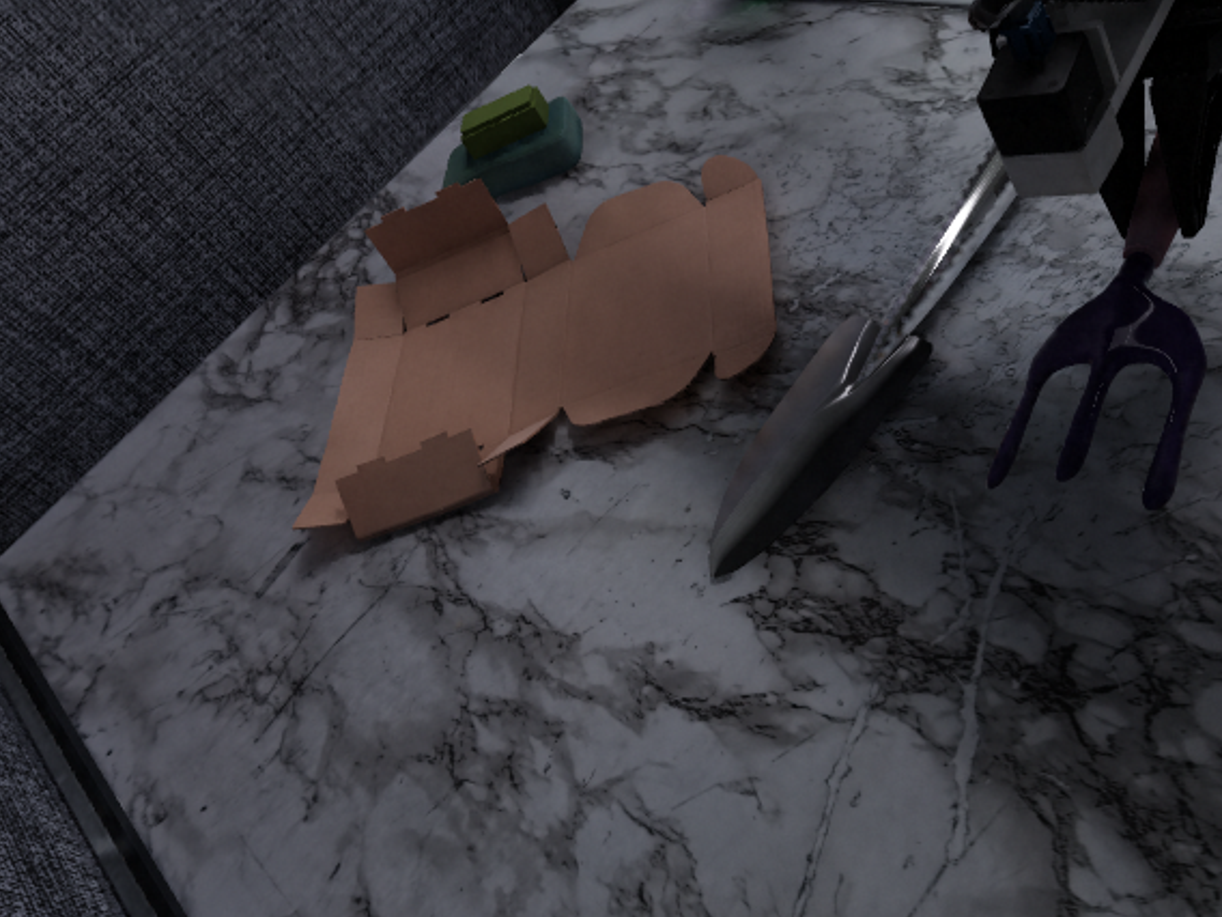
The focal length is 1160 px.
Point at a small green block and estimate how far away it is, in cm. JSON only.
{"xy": [515, 106], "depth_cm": 85.2}
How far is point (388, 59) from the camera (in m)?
1.037
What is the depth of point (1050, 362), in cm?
46.5
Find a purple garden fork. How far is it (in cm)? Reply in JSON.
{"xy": [1147, 326], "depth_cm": 44.6}
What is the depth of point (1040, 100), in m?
0.370
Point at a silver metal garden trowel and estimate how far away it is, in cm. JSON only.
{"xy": [762, 483], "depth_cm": 56.9}
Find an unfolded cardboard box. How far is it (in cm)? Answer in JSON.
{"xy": [603, 321], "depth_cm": 72.2}
